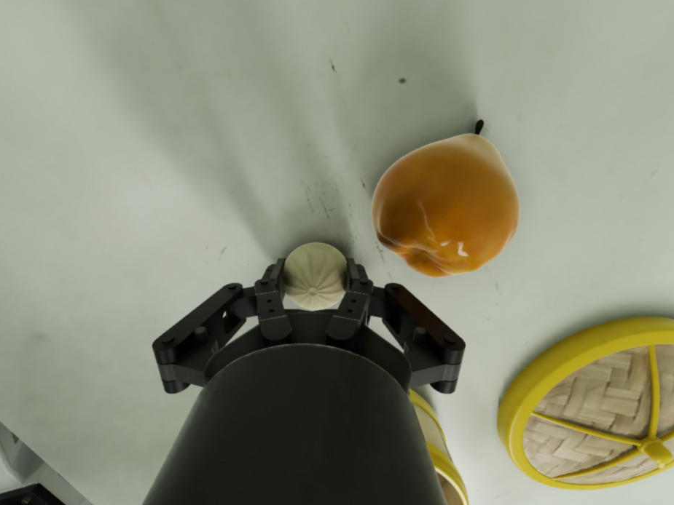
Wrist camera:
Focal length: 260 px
range the orange fruit at pixel <463, 224> to the yellow rimmed bamboo steamer lid at pixel <647, 410> = 286 millimeters
camera-to-orange fruit at pixel <463, 224> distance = 126 millimeters
the white bun at pixel <313, 289> z-depth = 176 millimeters
the surface at <287, 124> range from camera = 173 millimeters
camera range to the surface at <560, 383> = 250 millimeters
Euclidean the surface at <116, 356>–the white bun at pixel <313, 289> = 215 millimeters
range to the surface at <116, 356> = 239 millimeters
